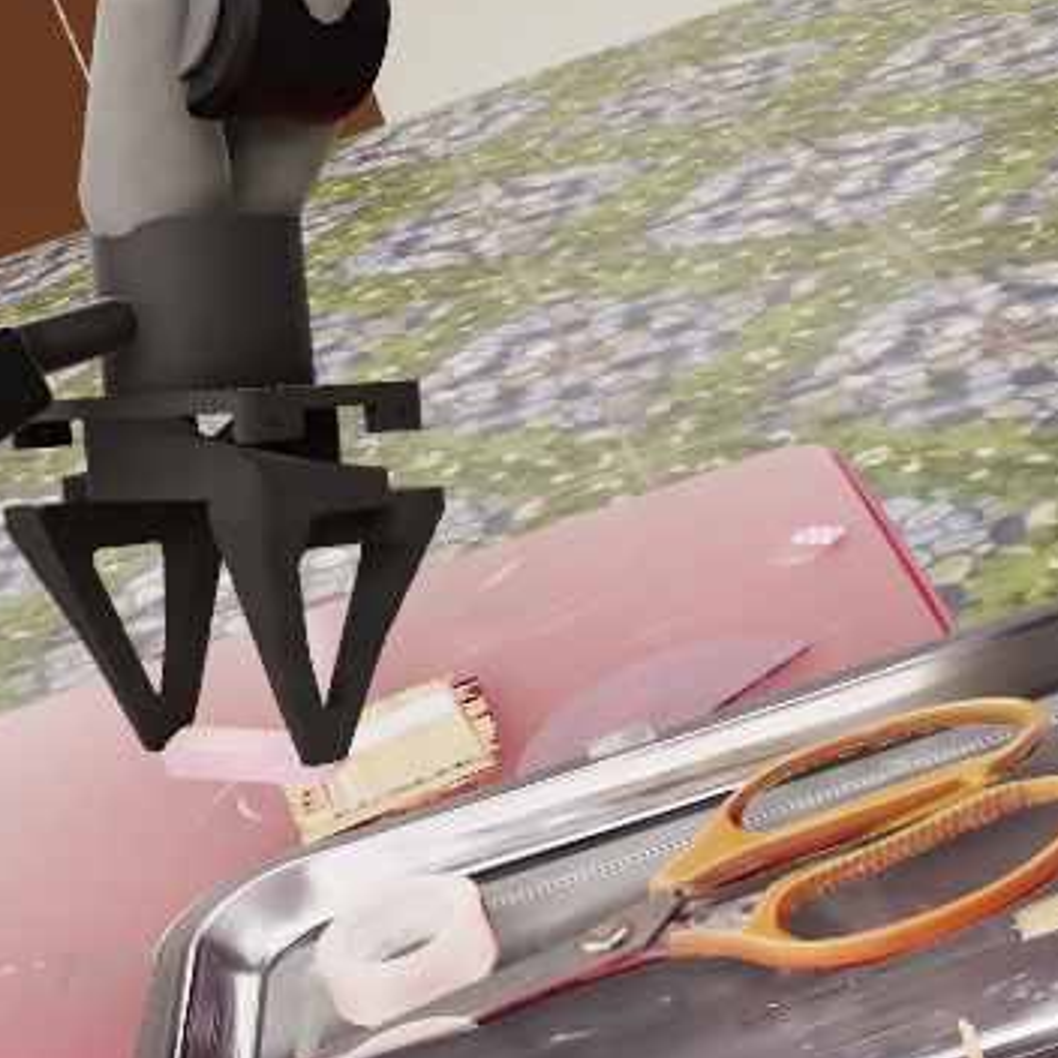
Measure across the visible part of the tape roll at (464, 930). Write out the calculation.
Physical span ≈ 4.7 cm
Edges: (324, 981), (486, 908)
Span in pixels = √((486 - 324)² + (981 - 908)²) = 178 px
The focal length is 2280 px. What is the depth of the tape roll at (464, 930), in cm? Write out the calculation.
Distance from the camera = focal length · physical span / span in pixels = 2280 · 4.7 / 178 = 60.2 cm
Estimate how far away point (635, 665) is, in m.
0.749
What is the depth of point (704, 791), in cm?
65.9
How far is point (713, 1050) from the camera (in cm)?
55.2
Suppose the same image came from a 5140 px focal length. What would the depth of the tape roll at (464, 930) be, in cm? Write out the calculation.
Distance from the camera = focal length · physical span / span in pixels = 5140 · 4.7 / 178 = 135.7 cm
